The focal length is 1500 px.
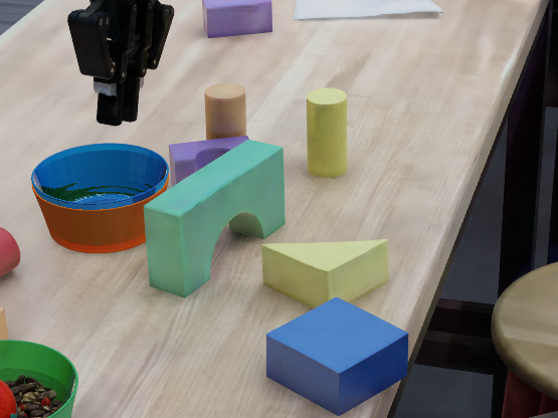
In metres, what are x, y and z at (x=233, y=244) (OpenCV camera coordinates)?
(-0.039, 0.031, 1.300)

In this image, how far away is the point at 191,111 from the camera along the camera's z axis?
5.111 ft

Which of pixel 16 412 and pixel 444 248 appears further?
pixel 444 248

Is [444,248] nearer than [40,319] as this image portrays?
No

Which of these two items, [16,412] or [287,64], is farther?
[287,64]

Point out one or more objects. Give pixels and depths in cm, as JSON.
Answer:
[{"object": "blue block", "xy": [344, 370], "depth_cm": 105.6}, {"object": "green bowl", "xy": [16, 357], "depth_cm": 107.8}, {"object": "yellow triangular block", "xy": [292, 270], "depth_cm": 120.5}, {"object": "blue bowl", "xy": [139, 179], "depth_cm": 135.2}, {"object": "orange bowl", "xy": [110, 237], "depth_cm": 127.5}]

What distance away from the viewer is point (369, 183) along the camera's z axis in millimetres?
1401

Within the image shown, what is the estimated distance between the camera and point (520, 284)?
1842 millimetres

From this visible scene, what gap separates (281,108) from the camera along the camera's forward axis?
156.0cm

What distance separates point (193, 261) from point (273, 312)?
0.08 m

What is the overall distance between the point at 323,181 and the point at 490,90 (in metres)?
0.28

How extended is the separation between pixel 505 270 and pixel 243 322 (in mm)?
1163

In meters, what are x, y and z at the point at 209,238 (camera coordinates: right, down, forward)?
(-0.057, 0.024, 1.232)

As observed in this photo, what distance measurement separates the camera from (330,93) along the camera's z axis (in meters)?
1.40

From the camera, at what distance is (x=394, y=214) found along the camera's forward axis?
1.34 metres

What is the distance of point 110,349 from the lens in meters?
1.16

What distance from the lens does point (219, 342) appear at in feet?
3.81

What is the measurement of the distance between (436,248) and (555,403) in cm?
79.6
